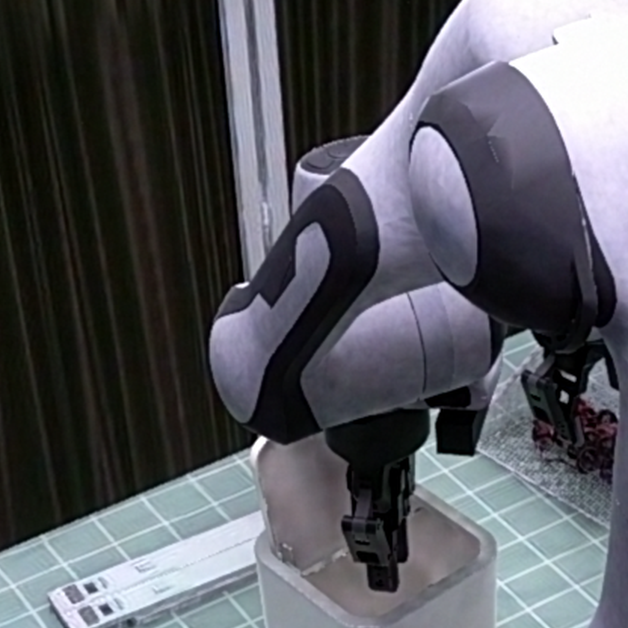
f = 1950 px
does the silver folded stand at (156, 591) exceed 400 cm in distance from the camera
No.

Quick one: depth of the white wire mesh basket at (518, 373), in cm? Roughly is fine. Number only.
175

how about point (574, 581), is it farther than 310 cm from the camera
No.

Depth reading at point (403, 429), in cm? Roughly is fine. Number only.
131

How far back from the lens is point (583, 246), in cm? Roughly is fine. Number only.
76

